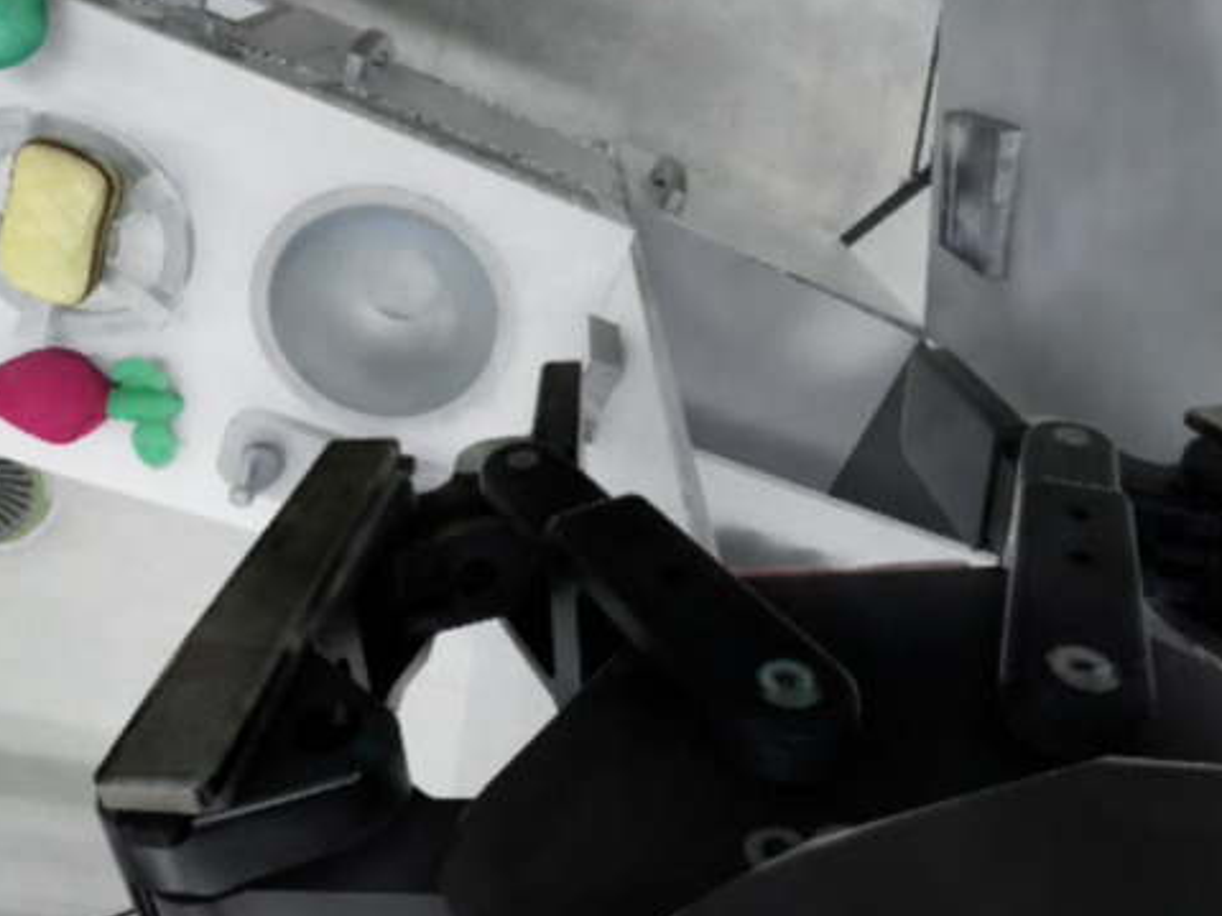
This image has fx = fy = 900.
Input: Please work out how wide the sink basin is.
Output: 16.4 centimeters.
Input: What is the longest dimension of the yellow plushy located at x=42, y=192?
Output: 8.5 centimeters.
Input: The yellow plushy located at x=42, y=192 and the sink basin: which of them is farther from the lens?
Output: The sink basin.
